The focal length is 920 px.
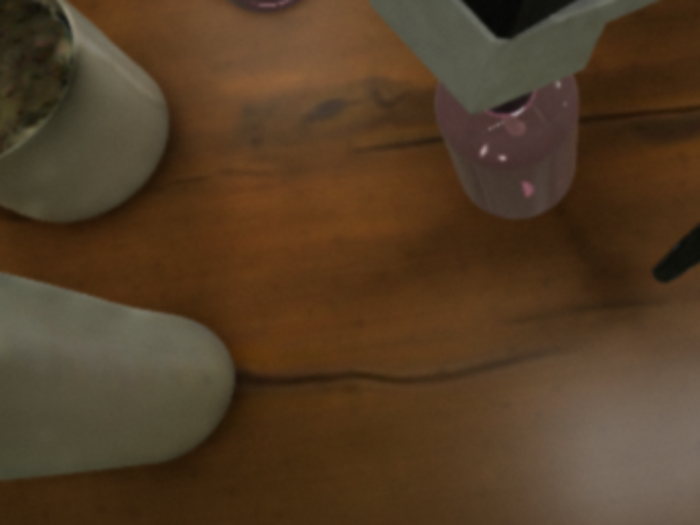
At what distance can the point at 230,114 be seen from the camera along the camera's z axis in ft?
1.764

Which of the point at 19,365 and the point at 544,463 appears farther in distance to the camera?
the point at 544,463

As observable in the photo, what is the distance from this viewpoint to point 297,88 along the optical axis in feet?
1.746

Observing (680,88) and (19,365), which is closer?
(19,365)

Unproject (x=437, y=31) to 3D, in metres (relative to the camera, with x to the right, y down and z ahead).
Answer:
(0.014, -0.037, 0.145)

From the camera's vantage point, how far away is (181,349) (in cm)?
45.1

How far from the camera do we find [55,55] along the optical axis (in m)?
0.447

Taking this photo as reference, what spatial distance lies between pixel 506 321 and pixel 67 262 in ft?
0.794

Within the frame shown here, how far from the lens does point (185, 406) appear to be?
45.1 centimetres

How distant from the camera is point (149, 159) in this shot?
0.524 metres

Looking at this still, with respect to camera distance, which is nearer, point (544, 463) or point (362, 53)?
point (544, 463)

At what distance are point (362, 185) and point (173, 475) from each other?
0.587ft

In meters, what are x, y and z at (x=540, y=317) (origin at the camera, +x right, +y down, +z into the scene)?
(0.100, 0.029, 0.475)

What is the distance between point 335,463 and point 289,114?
0.633 feet

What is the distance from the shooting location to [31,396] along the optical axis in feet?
1.119

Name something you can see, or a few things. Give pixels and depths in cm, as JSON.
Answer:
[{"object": "potted plant", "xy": [78, 142], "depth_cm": 46.4}]

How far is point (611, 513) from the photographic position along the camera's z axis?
0.448 metres

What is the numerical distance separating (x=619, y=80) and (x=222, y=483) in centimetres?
30.0
